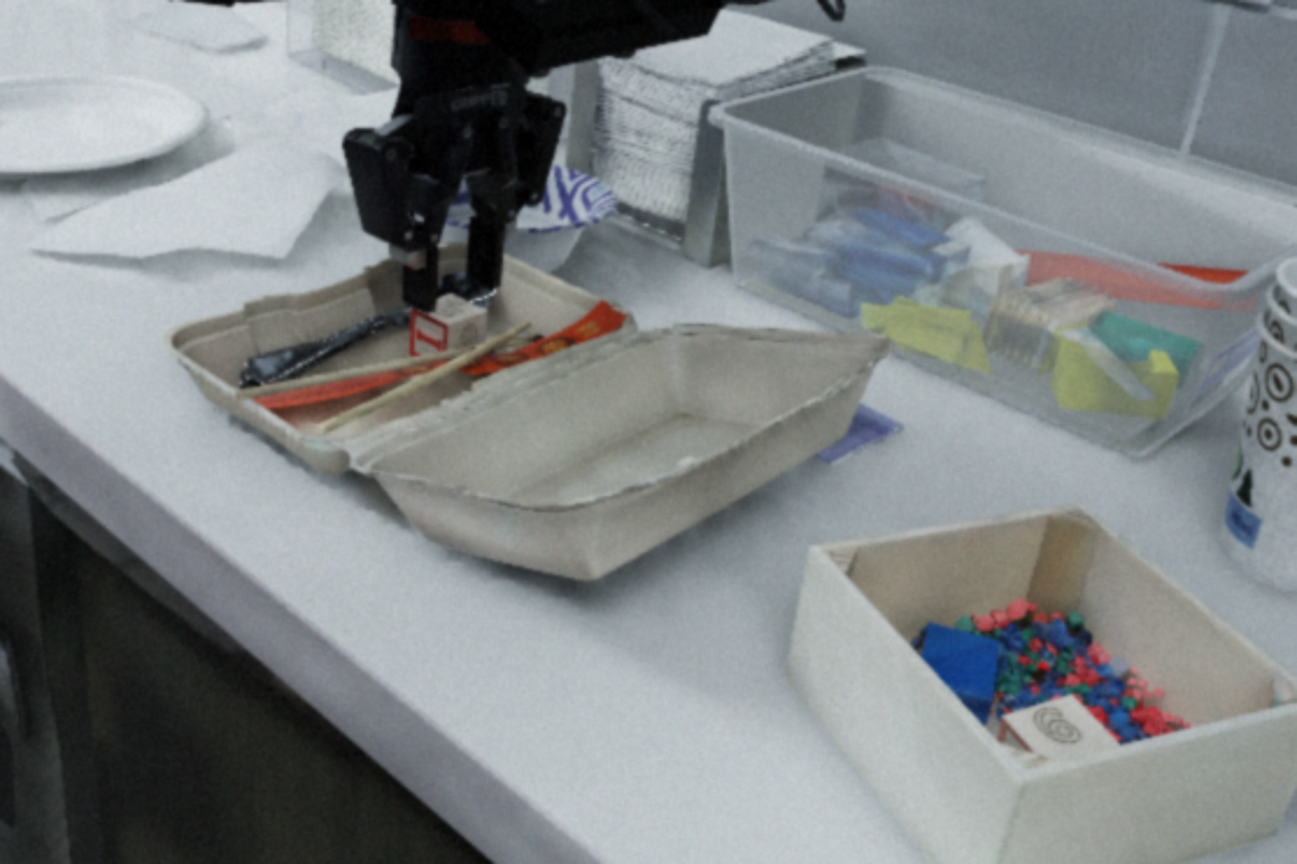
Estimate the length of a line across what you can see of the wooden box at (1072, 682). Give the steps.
Real size ≈ 15.2 cm
Edge pixels: (842, 749), (1245, 633)
Size in the image = sqrt((1245 - 842)^2 + (749 - 633)^2) = 419 px
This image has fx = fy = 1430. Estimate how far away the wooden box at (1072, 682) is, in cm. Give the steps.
Distance from the camera = focal length * real size / size in the image = 1430 * 15.2 / 419 = 51.9 cm
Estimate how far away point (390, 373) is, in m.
0.754
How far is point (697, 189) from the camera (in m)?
0.933
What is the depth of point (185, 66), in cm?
126.2
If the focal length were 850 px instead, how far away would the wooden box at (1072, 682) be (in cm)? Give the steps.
Distance from the camera = focal length * real size / size in the image = 850 * 15.2 / 419 = 30.8 cm
